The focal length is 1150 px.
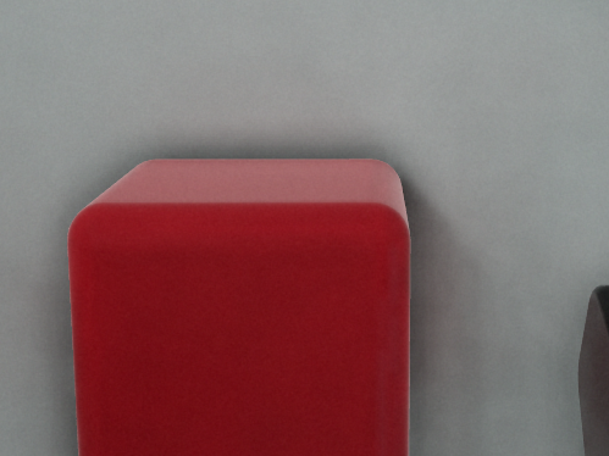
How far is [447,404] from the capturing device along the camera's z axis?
0.364ft

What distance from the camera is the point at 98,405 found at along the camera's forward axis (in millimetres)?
85

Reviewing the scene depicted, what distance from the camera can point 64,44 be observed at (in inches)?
4.16

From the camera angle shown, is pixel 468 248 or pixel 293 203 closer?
pixel 293 203

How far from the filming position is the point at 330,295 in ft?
0.27

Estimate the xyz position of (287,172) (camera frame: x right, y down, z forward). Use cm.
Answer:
(-0.1, -0.5, 9.7)

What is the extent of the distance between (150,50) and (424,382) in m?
0.04

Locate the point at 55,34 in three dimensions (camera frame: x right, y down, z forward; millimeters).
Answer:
(-23, -18, 105)

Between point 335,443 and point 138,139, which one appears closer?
point 335,443

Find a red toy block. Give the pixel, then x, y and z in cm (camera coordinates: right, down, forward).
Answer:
[205, 315], at (-0.7, 0.6, 8.3)

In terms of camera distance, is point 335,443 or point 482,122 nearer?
point 335,443

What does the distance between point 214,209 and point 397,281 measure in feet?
0.05

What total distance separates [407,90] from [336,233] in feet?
0.09

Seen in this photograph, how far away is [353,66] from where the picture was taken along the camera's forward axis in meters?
0.10

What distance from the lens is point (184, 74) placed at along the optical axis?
0.11 metres

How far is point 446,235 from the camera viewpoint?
107mm

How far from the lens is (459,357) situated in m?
0.11

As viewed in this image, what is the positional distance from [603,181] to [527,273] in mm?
11
